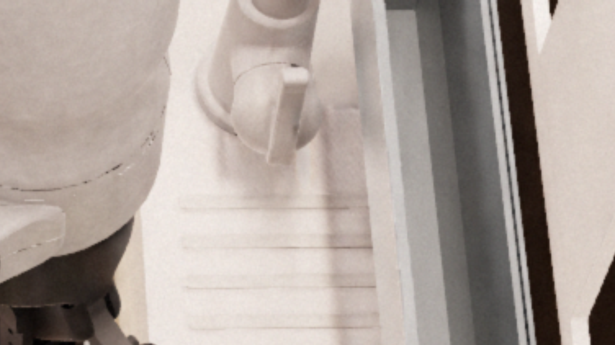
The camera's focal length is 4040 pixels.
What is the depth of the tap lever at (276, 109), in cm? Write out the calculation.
True span ~ 4.0 cm
Edges: (276, 64), (276, 165)
Span in the image = 165 - 64 = 101 px
Distance = focal length * true span / span in the image = 4040 * 4.0 / 101 = 160.0 cm
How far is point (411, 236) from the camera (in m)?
1.593
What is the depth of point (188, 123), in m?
1.662
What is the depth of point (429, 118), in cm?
161.2
